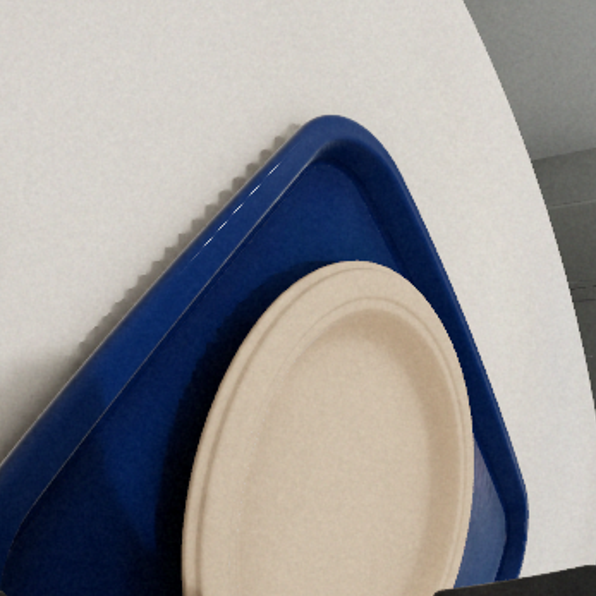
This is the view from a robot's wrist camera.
**which one is more distant the surface at x=284, y=526 or the surface at x=425, y=478**
The surface at x=425, y=478.

**Range to the surface at x=239, y=402?**
17.1 cm.

**Tell me the distance from the camera to the surface at x=261, y=490.**
20.1 cm.

**Judging by depth only, is the surface at x=83, y=486 nearer to the viewer than the surface at x=191, y=371?**
Yes.

